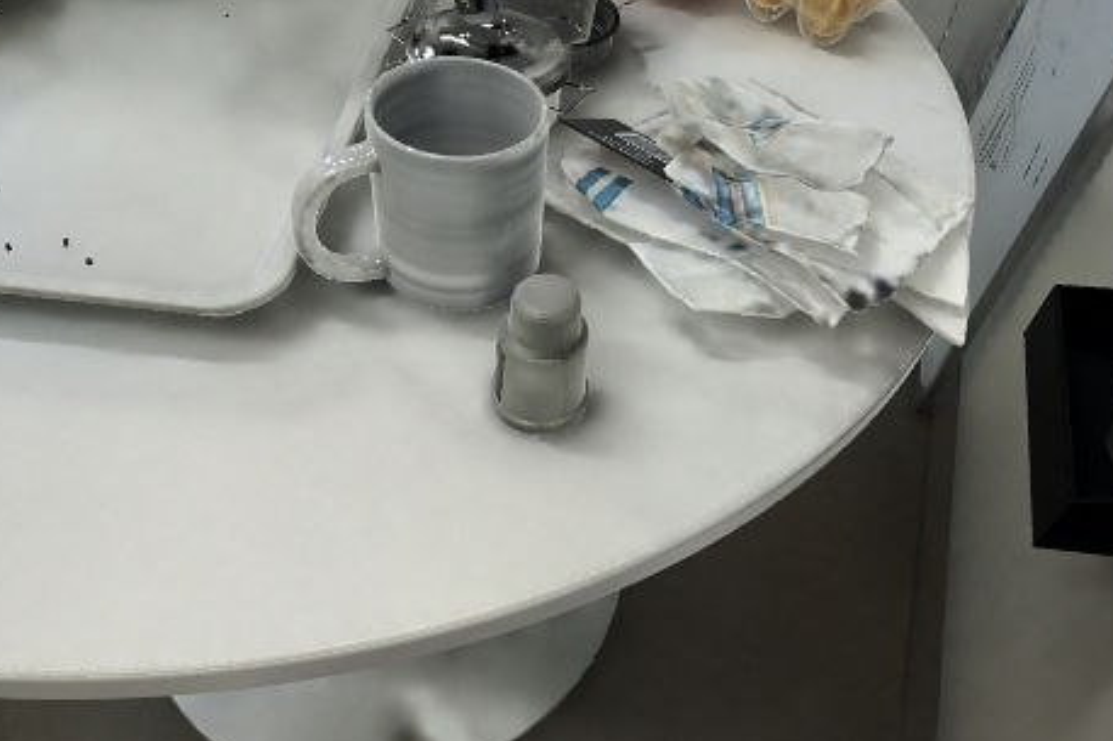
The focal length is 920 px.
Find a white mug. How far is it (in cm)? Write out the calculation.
Pixel: (428, 166)
Opposite edges: (304, 172), (544, 189)
Apparent span = √((544 − 304)² + (189 − 172)²) = 241 px
Real span ≈ 10.5 cm
Distance = focal length × real span ÷ apparent span = 920 × 10.5 ÷ 241 = 40.1 cm
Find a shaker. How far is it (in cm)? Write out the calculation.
Pixel: (552, 397)
Opposite edges: (496, 371), (587, 377)
Apparent span = √((587 − 496)² + (377 − 371)²) = 91 px
Real span ≈ 4.0 cm
Distance = focal length × real span ÷ apparent span = 920 × 4.0 ÷ 91 = 40.4 cm
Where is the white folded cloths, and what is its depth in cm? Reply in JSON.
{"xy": [781, 183], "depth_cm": 46.7}
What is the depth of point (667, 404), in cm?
43.5
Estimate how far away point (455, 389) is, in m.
0.421
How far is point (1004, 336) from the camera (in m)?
1.220
